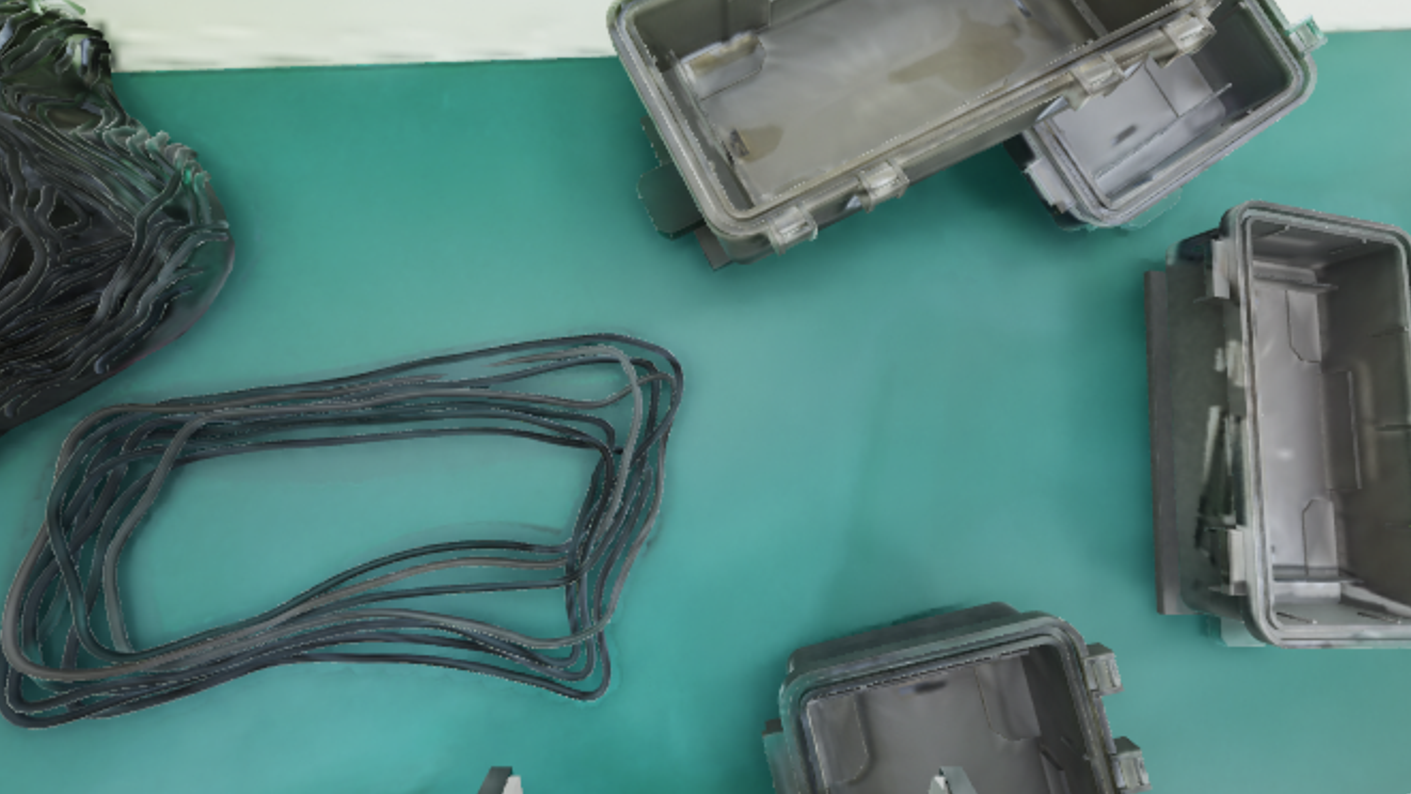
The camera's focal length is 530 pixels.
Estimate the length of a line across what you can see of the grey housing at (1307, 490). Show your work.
Physical size: about 17.8 cm
Endpoints: (1297, 207), (1314, 648)
Size in the image = sqrt((1314 - 1297)^2 + (648 - 207)^2) = 441 px
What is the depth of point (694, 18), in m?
0.191
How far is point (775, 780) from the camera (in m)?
0.174
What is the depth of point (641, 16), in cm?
18.1
